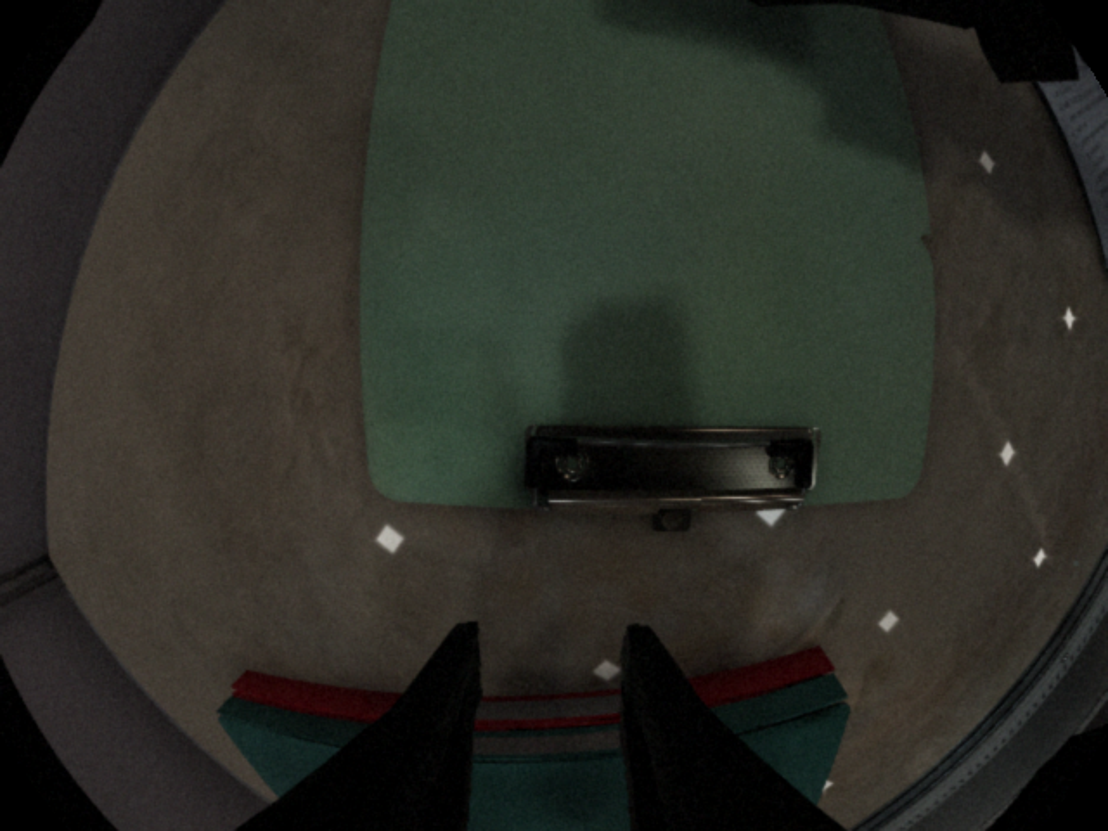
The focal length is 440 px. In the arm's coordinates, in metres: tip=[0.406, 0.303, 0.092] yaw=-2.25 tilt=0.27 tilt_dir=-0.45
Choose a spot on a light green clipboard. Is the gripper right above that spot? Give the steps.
Light green clipboard: pixel (648, 231)
Where the gripper would land: (565, 539)
Gap right in the image ≈ 0.025 m
Gap up in the image ≈ 0.105 m
Image right, in the arm's axes = (cos(yaw), sin(yaw)) = (cos(-2.25), sin(-2.25)) = (-0.628, -0.778)
Image up, in the arm's axes = (-sin(yaw), cos(yaw)) = (0.778, -0.628)
Move = gap right × image right + gap up × image up = 0.025 × (-0.628, -0.778) + 0.105 × (0.778, -0.628) = (0.066, -0.085) m
Target = tip + move = (0.406, 0.303) + (0.066, -0.085) = (0.472, 0.218) m
Distance to move = √(0.066² + (-0.085)²) = 0.108 m
Lined up (within 0.02 m)? 0.108 ≥ 0.02, so no
